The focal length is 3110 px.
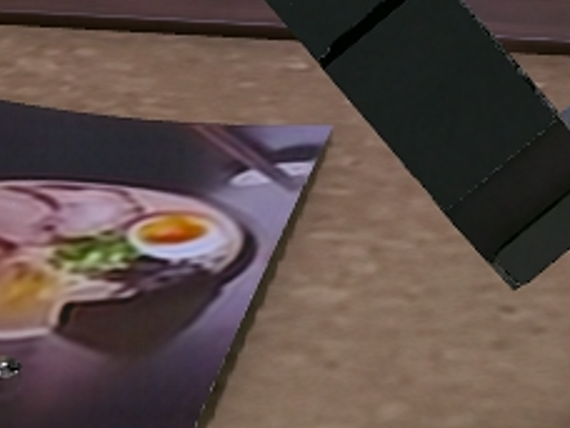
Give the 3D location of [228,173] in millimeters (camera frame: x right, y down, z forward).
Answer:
(-13, -9, 743)

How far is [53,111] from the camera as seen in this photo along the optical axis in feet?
2.541

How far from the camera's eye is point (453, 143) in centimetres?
51.9

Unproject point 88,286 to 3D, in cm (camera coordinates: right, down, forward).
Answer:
(-4.4, 1.6, 70.1)

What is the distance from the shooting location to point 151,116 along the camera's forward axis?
2.541 ft

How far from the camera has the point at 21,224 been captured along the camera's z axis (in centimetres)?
72.7

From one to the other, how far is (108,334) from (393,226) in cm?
7.8

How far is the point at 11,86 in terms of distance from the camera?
79.3cm

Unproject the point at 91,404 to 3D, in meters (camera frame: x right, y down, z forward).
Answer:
(-0.041, 0.040, 0.658)

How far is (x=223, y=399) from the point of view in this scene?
0.661 m

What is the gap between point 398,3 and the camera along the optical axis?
0.509 m

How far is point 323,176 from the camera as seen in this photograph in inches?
29.24

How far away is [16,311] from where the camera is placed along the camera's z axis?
693 mm

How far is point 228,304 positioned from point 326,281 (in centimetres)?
2.6
